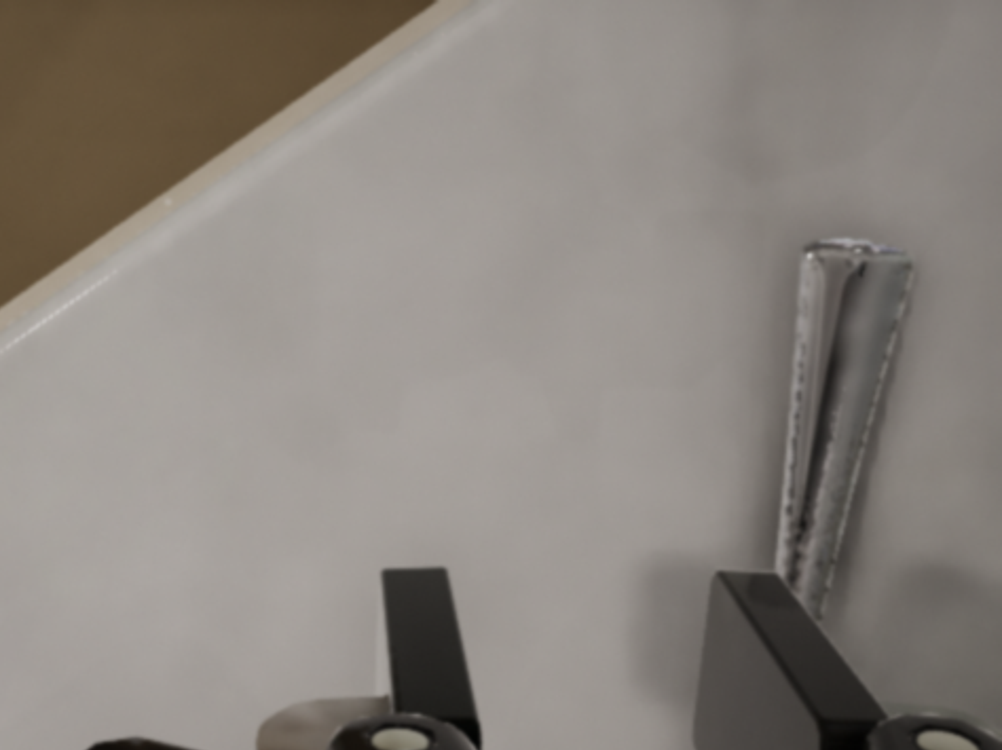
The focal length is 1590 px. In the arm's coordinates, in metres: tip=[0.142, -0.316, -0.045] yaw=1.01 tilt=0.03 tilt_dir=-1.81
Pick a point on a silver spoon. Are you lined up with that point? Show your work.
Silver spoon: at (844, 284)
Going straight down, the gripper lands at: (514, 487)
Gap right in the picture ≈ 0.040 m
Gap up in the picture ≈ 0.030 m
Picture right, in the arm's axes = (cos(yaw), sin(yaw)) = (cos(1.01), sin(1.01)) = (0.532, 0.847)
Picture up, in the arm's axes = (-sin(yaw), cos(yaw)) = (-0.847, 0.532)
Move = gap right * picture right + gap up * picture up = 0.040 * (0.532, 0.847) + 0.030 * (-0.847, 0.532) = (-0.004, 0.050) m
Goal = tip + move = (0.142, -0.316) + (-0.004, 0.050) = (0.138, -0.266) m
Distance to move = sqrt((-0.004)^2 + 0.050^2) = 0.050 m
Lined up (within 0.02 m)? 0.050 >= 0.02, so no
